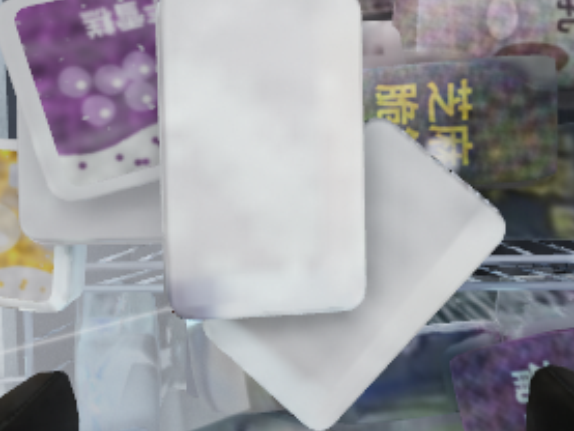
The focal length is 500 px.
the surface at (119, 32) distance to camera - 15 cm
Euclidean distance the surface at (119, 32) to the surface at (181, 79) - 3 cm
measured depth of the surface at (181, 79) - 14 cm
the surface at (434, 218) camera depth - 16 cm
